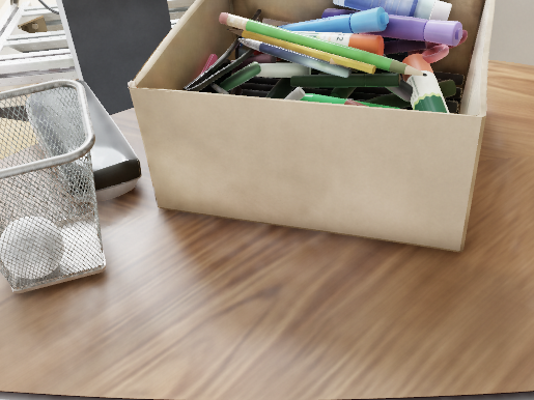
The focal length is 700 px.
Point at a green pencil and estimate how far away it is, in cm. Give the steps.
Location: (283, 35)
Edges: (220, 16), (427, 75)
Size in pixels = √((427 - 220)² + (75 - 16)²) = 215 px
Real size ≈ 17.8 cm
Distance from the camera = focal length × real size / size in pixels = 700 × 17.8 / 215 = 58.0 cm
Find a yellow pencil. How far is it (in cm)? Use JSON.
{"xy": [253, 35], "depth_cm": 56.7}
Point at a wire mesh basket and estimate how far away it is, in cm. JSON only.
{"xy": [85, 261], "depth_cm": 49.1}
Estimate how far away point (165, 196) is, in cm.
52.4
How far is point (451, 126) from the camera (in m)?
0.413
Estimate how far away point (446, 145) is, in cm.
42.2
